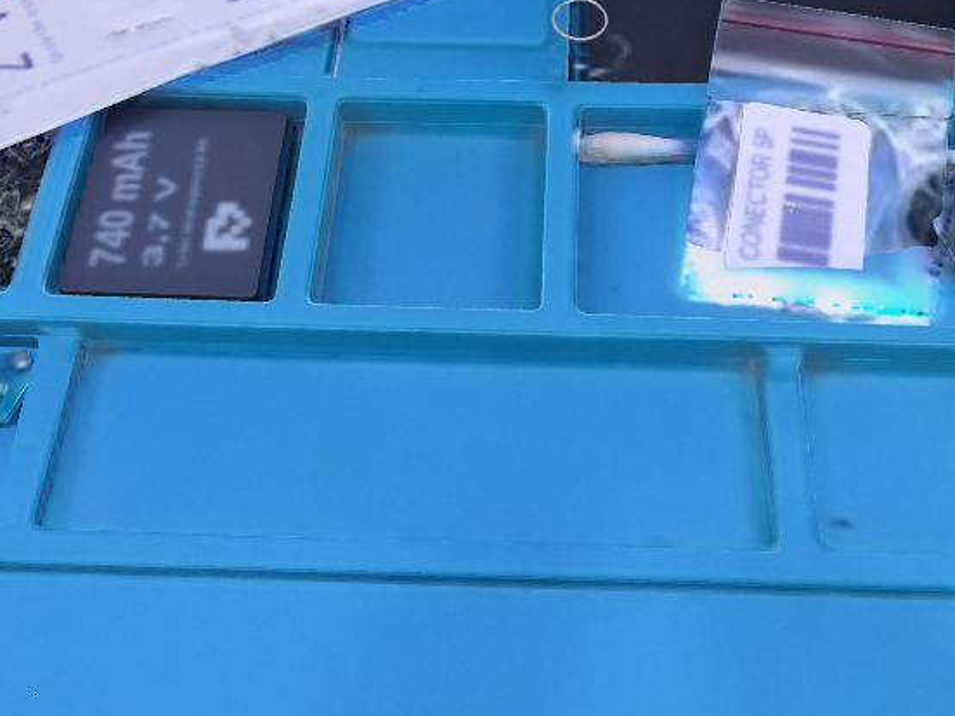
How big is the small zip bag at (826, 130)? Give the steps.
Actual span: about 4.6 cm
Endpoints: (806, 266), (845, 12)
Span in the image = sqrt((845 - 806)^2 + (266 - 12)^2) = 257 px
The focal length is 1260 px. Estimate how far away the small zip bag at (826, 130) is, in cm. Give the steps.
Depth = focal length * actual span / span in the image = 1260 * 4.6 / 257 = 22.6 cm
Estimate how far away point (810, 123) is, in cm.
21.5
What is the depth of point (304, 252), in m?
0.199
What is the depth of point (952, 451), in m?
0.192
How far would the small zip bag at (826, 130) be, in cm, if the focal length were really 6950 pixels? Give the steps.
Depth = focal length * actual span / span in the image = 6950 * 4.6 / 257 = 124.4 cm
